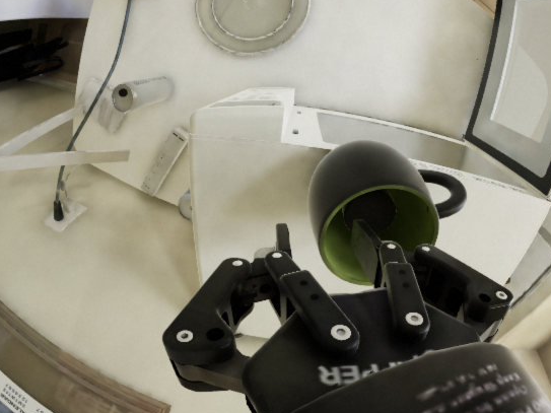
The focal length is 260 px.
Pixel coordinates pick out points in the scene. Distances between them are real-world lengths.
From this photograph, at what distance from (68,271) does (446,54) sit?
3.010ft

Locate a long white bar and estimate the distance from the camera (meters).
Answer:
(163, 158), 0.587 meters

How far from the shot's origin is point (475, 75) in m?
0.421

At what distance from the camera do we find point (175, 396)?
1.059ft

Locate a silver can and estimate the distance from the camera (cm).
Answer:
[148, 91], 43.0 cm

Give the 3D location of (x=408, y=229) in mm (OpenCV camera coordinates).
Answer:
(122, 21, 219)

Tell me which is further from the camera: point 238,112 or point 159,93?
point 159,93

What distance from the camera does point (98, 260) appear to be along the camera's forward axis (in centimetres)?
46.6

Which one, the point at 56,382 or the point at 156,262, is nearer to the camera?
the point at 56,382

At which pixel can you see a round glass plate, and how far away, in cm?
(250,10), 41.8 cm

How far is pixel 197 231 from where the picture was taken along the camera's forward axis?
1.076 feet

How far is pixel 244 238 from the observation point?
32.5cm

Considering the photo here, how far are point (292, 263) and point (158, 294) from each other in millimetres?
457

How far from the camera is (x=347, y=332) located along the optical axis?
6.8 centimetres

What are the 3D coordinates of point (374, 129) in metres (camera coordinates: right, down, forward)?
(0.196, -0.152, 0.477)

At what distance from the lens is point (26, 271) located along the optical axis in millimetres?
351

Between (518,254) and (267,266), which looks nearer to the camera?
(267,266)

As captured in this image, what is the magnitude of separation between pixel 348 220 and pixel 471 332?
138mm

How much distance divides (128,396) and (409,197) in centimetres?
45.9

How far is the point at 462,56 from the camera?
0.407 metres
